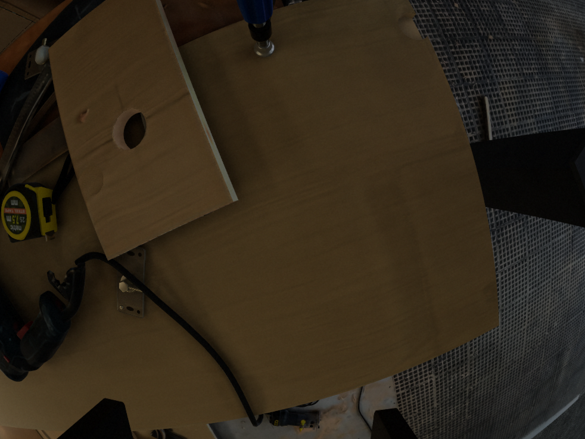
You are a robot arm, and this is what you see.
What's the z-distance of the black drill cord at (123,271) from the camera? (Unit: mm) 253mm.
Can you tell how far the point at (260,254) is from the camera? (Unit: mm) 278mm.
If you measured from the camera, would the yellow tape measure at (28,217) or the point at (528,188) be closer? The yellow tape measure at (28,217).
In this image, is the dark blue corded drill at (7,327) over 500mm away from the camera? No.
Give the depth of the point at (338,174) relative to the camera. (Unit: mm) 269mm.
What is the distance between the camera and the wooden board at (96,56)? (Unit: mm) 222mm.
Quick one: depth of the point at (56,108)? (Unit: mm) 273mm.
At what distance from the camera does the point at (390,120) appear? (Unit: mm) 263mm.
